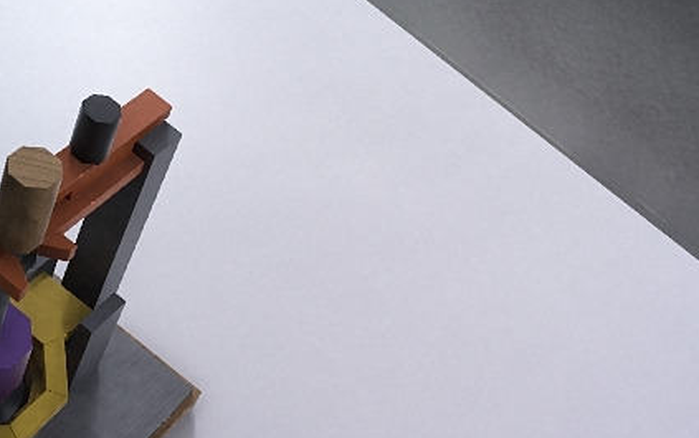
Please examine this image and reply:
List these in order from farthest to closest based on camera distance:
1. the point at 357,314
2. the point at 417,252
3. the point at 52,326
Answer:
the point at 417,252
the point at 357,314
the point at 52,326

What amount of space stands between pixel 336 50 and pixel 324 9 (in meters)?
0.05

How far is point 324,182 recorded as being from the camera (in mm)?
776

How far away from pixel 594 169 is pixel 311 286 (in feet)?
4.87

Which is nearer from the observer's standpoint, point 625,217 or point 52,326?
point 52,326

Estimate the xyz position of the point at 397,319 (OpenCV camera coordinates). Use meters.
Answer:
(0.032, 0.066, 0.727)

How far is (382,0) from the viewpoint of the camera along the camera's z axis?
2171 millimetres

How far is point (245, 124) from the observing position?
78.0 centimetres

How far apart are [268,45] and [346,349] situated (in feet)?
0.87

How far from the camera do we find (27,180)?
395 mm

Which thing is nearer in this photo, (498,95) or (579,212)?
(579,212)

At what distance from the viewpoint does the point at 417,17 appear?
2.18 m

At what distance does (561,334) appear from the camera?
775 mm

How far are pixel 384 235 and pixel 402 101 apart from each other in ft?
0.46

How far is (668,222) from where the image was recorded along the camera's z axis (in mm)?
2100

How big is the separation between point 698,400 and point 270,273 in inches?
12.83

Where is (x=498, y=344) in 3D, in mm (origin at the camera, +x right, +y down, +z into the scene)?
(101, 85, 747)

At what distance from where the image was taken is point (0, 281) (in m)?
0.42

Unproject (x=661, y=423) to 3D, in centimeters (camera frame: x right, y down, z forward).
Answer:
(21.7, 14.2, 76.1)

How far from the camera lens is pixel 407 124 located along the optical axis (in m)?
0.85

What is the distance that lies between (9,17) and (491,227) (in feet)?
1.22

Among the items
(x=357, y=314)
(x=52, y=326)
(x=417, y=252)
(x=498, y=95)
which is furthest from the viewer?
(x=498, y=95)

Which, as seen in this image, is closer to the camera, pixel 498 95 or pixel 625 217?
pixel 625 217
